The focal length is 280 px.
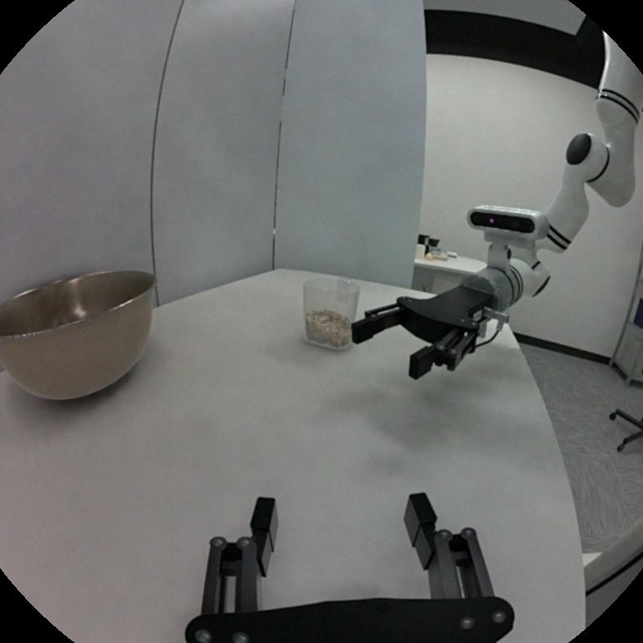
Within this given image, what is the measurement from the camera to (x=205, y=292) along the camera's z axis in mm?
536

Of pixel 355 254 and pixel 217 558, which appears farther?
pixel 355 254

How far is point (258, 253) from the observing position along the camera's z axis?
0.708 meters

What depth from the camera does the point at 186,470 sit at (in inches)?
6.22

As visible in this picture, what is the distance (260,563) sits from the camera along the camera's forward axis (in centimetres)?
7.0

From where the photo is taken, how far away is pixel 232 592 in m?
0.087

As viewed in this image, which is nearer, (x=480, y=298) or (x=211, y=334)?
(x=480, y=298)

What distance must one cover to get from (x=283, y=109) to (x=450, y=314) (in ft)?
2.416

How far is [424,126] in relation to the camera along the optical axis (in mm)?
566

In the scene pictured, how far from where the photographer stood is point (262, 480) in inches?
6.32

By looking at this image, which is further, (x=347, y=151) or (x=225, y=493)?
(x=347, y=151)

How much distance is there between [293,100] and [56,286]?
0.720 metres

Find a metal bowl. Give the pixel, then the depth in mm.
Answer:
(63, 357), 151 mm

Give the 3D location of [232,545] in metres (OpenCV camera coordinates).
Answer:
(-0.033, 0.084, 0.077)

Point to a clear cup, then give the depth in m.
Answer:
(320, 319), 0.334 m

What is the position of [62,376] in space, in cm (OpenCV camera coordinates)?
(-21.2, 4.5, 15.6)

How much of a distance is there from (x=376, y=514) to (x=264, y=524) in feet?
0.287

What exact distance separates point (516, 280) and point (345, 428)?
26.3 centimetres

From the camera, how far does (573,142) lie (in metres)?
0.208
